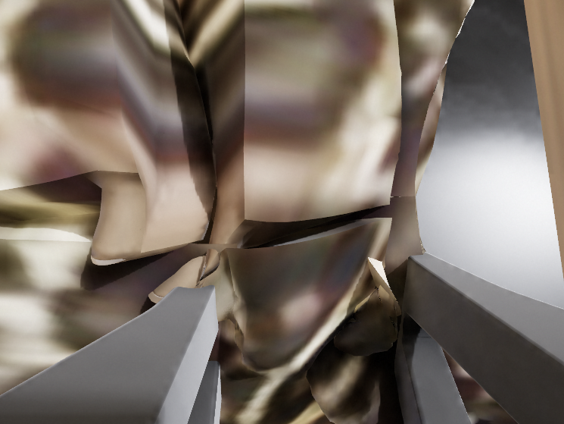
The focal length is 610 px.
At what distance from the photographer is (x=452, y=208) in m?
0.276

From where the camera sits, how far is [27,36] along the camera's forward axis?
8.5 cm

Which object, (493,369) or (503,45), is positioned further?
(503,45)

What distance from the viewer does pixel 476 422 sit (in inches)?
4.58

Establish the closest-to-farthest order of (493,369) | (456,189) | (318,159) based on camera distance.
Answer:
(493,369) → (318,159) → (456,189)

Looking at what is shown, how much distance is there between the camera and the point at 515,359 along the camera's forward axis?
0.065 metres

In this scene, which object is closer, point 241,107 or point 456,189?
point 241,107

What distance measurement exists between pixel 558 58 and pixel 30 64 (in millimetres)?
1180

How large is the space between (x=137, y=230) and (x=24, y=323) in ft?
0.089

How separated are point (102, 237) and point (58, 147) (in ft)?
0.048

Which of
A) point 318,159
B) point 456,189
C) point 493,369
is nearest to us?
point 493,369

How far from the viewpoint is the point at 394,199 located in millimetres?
100

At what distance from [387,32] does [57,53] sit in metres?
0.049

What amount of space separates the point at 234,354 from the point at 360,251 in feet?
0.091

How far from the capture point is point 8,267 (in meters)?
0.092

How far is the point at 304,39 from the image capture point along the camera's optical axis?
0.292ft

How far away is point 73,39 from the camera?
0.273 feet

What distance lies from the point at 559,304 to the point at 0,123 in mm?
247

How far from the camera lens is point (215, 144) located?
9.7 centimetres

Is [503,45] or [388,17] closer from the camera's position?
[388,17]

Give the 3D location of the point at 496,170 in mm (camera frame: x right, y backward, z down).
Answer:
(96, -281, -19)

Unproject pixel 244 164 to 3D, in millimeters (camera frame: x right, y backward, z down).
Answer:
(-5, -88, -7)

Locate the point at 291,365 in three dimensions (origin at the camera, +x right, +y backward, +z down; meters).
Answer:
(0.002, -0.103, 0.026)
